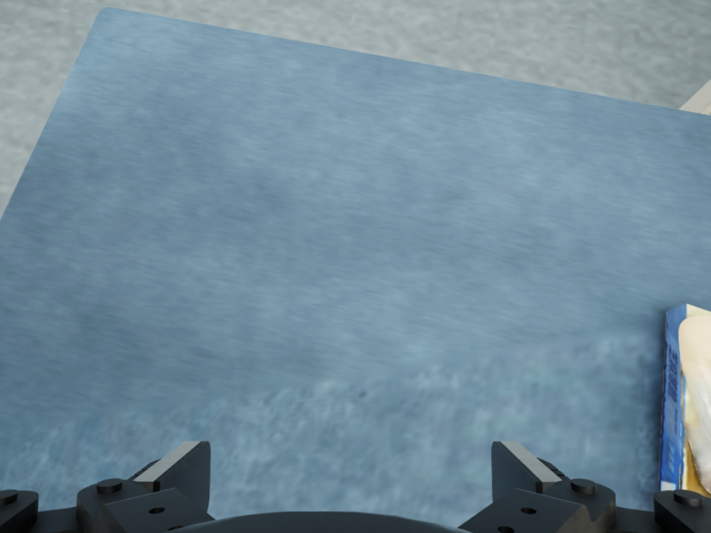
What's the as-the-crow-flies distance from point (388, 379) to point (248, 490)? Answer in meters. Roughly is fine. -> I'd say 0.12 m.
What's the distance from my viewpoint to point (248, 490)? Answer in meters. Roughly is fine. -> 0.31 m.
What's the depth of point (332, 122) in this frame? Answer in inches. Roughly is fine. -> I'd say 15 in.
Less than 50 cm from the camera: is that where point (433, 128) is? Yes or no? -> Yes.
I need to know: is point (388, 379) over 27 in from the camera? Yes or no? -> No.
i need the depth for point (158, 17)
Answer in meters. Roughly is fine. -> It's roughly 0.43 m from the lens.
